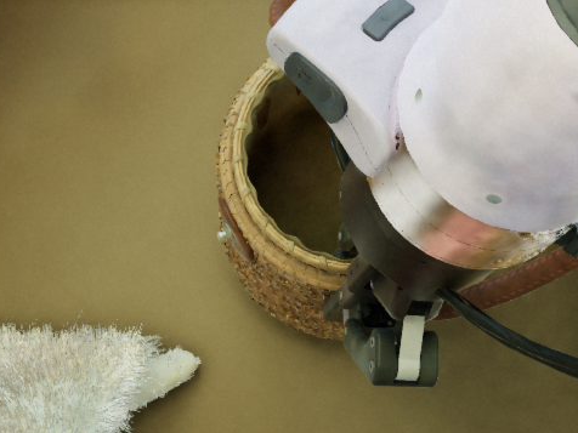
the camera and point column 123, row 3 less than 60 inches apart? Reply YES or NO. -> YES
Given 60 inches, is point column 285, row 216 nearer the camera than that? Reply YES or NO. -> YES
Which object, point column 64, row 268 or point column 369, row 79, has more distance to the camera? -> Point column 64, row 268
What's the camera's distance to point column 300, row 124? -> 37.5 inches
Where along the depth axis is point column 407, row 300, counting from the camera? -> 28.9 inches
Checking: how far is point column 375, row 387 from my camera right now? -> 37.1 inches
